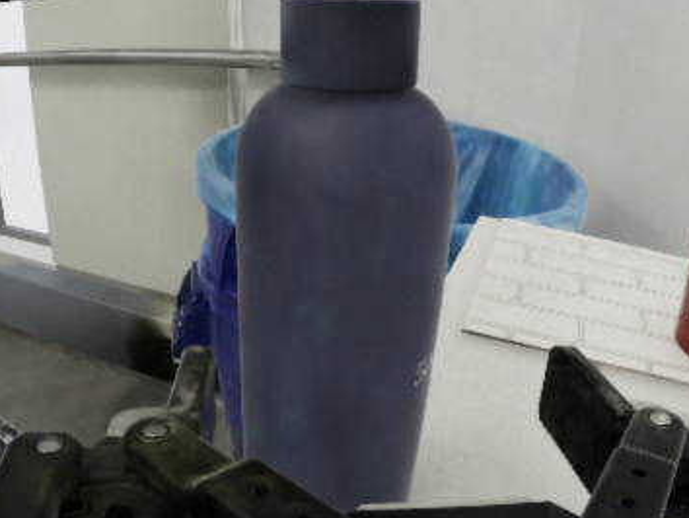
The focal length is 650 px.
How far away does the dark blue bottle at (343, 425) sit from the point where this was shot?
21.3 centimetres

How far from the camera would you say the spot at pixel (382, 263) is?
18.9 centimetres

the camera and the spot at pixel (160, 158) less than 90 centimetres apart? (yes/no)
No

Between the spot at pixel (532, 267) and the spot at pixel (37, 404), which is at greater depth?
The spot at pixel (37, 404)

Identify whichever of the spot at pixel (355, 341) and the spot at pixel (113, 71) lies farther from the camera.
The spot at pixel (113, 71)

